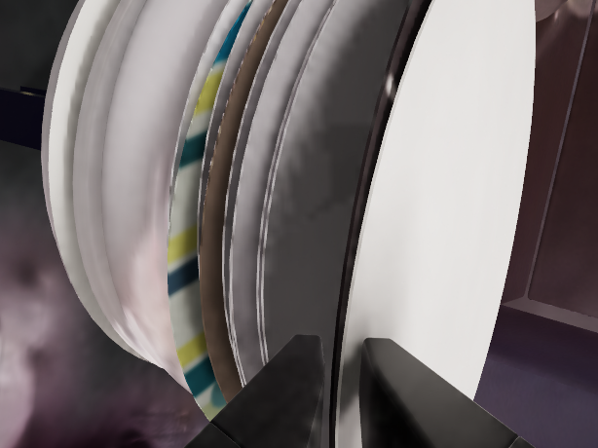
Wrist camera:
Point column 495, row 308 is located 4.7 in from the end effector's fingertips.
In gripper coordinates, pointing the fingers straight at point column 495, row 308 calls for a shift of 2.1 in to the right and 1.5 in down.
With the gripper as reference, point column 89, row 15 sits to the left.
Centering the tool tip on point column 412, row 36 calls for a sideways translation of 0.4 in to the right.
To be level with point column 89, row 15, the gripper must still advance 2.6 in.
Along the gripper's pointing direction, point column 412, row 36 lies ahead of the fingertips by 0.7 in.
